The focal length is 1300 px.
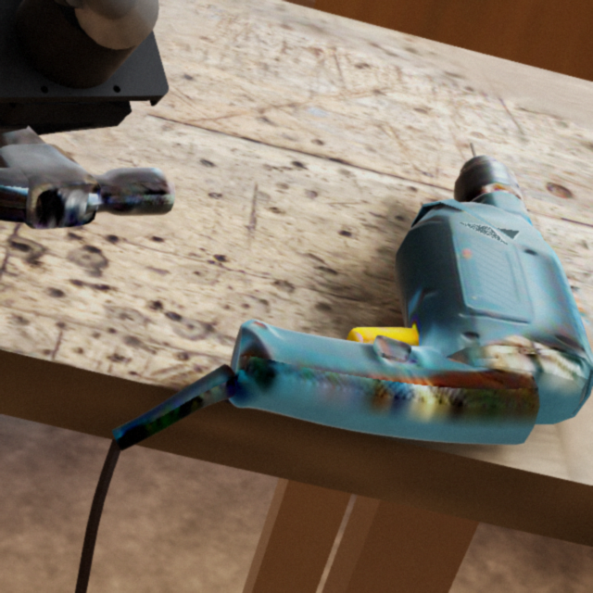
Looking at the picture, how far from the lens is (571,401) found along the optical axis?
709mm

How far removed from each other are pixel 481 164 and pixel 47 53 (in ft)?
1.20

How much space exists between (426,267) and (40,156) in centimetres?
22.9

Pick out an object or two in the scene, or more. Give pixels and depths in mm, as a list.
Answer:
- blue power drill (460, 332): 696 mm

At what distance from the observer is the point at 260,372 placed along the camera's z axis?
2.153ft

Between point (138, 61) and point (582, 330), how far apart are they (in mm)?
290

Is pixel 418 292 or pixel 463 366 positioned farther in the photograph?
pixel 418 292

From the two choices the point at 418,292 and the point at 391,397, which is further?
the point at 418,292

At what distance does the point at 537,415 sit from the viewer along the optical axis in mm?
712

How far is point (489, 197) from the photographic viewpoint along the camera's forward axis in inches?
33.68

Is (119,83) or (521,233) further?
(521,233)

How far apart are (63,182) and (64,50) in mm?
77

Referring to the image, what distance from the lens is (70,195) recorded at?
2.212 ft

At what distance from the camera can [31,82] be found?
63.6cm

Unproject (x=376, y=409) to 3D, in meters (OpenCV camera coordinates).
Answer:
(0.041, 0.058, 0.669)

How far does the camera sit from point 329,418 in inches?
26.43

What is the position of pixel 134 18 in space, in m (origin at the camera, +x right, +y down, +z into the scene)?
(-0.071, -0.122, 0.569)

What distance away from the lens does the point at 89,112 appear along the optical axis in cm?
67.3
